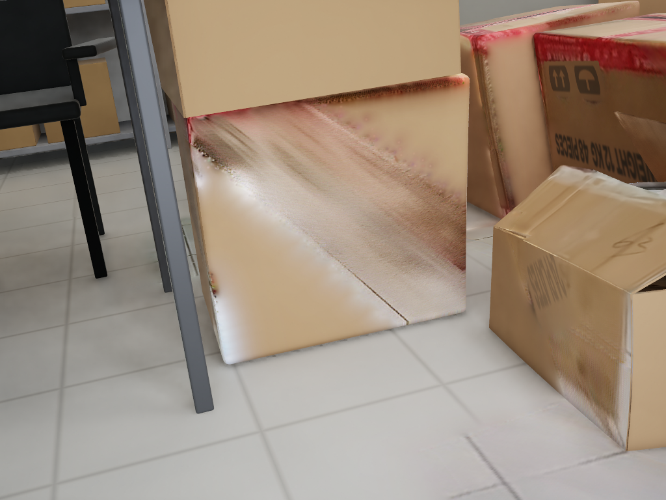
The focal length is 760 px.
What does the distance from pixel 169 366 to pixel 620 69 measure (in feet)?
3.487

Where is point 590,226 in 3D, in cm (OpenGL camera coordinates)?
(37.9, 3.5, -111.6)

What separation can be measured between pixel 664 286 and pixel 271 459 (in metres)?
0.613

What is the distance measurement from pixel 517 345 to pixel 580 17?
93.5cm

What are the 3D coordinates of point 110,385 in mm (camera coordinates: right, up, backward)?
(-395, -239, -1348)

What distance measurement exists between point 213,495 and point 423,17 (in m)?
0.795

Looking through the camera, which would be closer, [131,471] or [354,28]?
[131,471]

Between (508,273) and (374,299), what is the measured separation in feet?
0.857

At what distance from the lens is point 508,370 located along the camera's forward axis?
1248 millimetres

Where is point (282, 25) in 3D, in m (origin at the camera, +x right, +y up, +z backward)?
(-0.077, 0.341, -1.154)

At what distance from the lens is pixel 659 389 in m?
0.983

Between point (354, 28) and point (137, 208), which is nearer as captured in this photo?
point (354, 28)

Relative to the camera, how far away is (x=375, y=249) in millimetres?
1376

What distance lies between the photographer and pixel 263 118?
1246mm

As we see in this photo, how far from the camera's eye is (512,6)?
2816mm

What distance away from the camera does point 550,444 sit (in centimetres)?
104.5

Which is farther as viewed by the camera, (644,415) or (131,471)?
(131,471)

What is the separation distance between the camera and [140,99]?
1.054 meters

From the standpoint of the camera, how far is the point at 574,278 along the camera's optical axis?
1.067 meters

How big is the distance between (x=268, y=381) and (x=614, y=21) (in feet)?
3.911

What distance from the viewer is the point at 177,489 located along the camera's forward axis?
3.404ft

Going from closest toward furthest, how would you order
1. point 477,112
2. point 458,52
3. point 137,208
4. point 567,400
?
point 567,400 → point 458,52 → point 477,112 → point 137,208

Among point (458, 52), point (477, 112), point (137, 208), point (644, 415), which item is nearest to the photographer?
point (644, 415)
